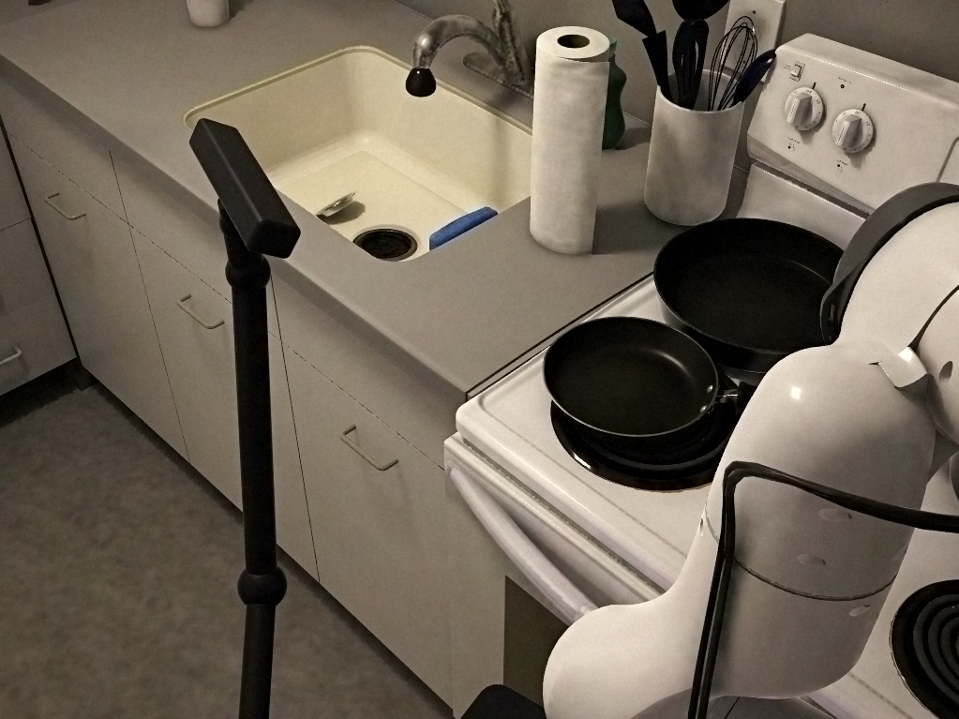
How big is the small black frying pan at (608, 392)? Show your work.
Real span ≈ 19.4 cm
Endpoints: (561, 333), (694, 422)
Span in pixels = √((694 - 561)² + (422 - 333)²) = 160 px
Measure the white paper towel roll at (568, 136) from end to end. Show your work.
Real span ≈ 30.1 cm
Endpoints: (563, 252), (574, 26)
Span in pixels = √((574 - 563)² + (252 - 26)²) = 226 px
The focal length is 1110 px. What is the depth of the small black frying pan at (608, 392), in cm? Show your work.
Depth = focal length · real span / span in pixels = 1110 · 19.4 / 160 = 134.6 cm
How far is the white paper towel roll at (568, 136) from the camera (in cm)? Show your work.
Depth = focal length · real span / span in pixels = 1110 · 30.1 / 226 = 147.8 cm
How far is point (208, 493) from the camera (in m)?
2.403
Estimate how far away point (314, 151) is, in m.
2.032
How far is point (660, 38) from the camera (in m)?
1.472
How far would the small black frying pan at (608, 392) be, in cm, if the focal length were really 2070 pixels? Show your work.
Depth = focal length · real span / span in pixels = 2070 · 19.4 / 160 = 251.0 cm
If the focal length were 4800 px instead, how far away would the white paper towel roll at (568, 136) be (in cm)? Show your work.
Depth = focal length · real span / span in pixels = 4800 · 30.1 / 226 = 639.3 cm
